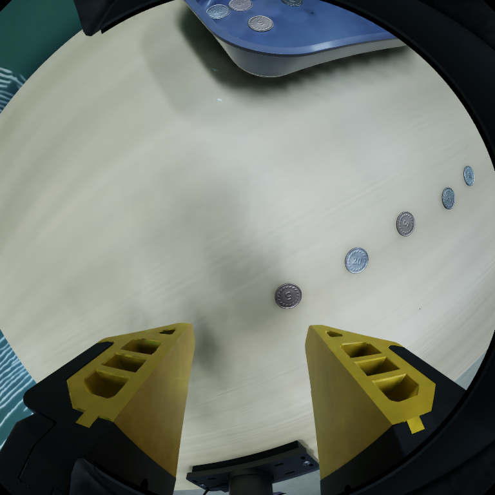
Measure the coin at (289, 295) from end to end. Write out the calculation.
Actual size ~ 2.4 cm
Endpoints: (274, 295), (301, 295)
Apparent size = 301 - 274 = 27 px
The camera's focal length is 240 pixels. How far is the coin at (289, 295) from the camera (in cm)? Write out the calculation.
Depth = focal length * actual size / apparent size = 240 * 2.4 / 27 = 21.3 cm
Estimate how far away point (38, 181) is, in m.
0.177
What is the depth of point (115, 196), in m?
0.184
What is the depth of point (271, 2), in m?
0.143
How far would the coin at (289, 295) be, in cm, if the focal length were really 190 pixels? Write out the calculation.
Depth = focal length * actual size / apparent size = 190 * 2.4 / 27 = 16.9 cm
